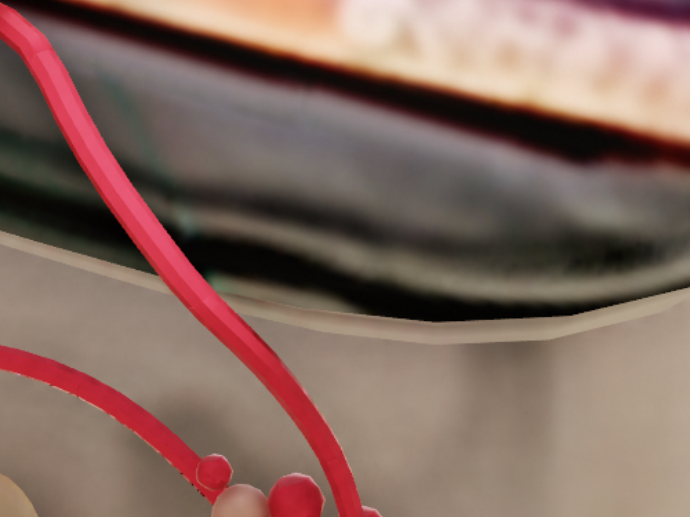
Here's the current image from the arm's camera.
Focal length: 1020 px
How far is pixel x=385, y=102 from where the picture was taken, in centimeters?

7

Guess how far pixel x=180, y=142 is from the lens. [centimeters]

7

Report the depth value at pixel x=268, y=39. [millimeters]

72

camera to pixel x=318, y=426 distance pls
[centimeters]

8

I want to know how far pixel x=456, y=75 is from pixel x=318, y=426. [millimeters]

28

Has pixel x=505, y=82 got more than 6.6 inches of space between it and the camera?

Nope

